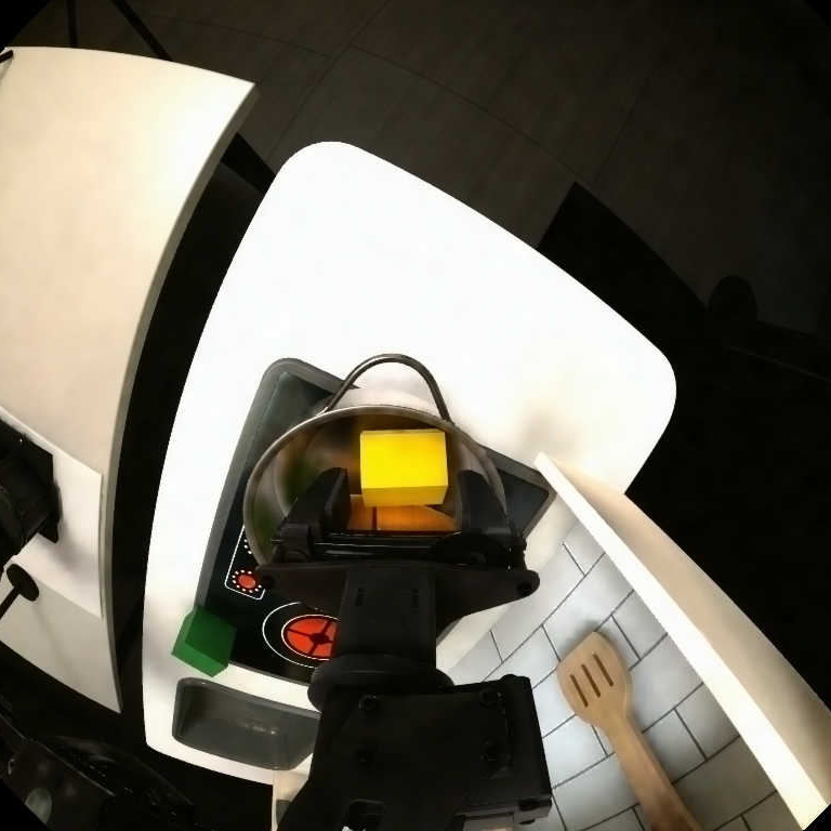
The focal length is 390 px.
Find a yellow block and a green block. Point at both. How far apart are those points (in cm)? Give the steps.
Yellow block: at (421, 473), depth ≈ 17.6 cm
Green block: at (206, 655), depth ≈ 20.3 cm
Offset across the image ≈ 20.8 cm
Depth offset = 20.3 - 17.6 = 2.7 cm
Total distance = sqrt(offset across the image^2 + depth offset^2) = sqrt(20.8^2 + 2.7^2) = 21.0 cm
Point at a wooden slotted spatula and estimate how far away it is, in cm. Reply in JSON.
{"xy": [597, 695], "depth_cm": 15.2}
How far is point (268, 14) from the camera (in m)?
0.45
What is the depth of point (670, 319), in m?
0.82
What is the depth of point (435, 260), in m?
0.18
